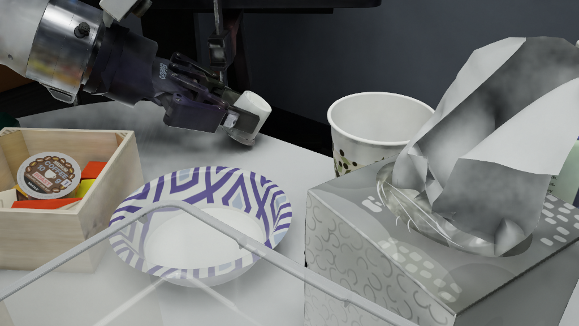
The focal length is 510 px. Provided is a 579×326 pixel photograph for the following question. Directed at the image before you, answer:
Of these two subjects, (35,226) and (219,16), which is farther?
(219,16)

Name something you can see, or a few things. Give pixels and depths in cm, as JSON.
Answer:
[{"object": "coffee pod", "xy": [52, 173], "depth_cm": 43.6}]

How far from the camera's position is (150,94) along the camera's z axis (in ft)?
1.63

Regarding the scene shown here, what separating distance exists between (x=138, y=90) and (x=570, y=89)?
15.29 inches

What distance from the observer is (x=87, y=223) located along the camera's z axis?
39.9 cm

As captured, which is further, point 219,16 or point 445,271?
point 219,16

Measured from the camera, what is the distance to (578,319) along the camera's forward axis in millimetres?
371

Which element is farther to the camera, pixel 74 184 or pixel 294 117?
pixel 294 117

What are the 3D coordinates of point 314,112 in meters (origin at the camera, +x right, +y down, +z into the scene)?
(0.096, -0.190, 1.919)

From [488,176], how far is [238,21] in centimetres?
50.4

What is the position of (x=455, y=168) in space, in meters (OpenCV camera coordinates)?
(0.075, 0.002, 0.228)

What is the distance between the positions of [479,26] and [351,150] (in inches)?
46.44

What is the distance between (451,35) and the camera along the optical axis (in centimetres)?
145.7

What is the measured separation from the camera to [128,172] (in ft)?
1.57

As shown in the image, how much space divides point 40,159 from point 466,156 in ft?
1.21

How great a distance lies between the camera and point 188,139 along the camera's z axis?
0.60 metres

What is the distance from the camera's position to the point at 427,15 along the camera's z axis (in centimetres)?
147.8

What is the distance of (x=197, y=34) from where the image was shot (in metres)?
0.79
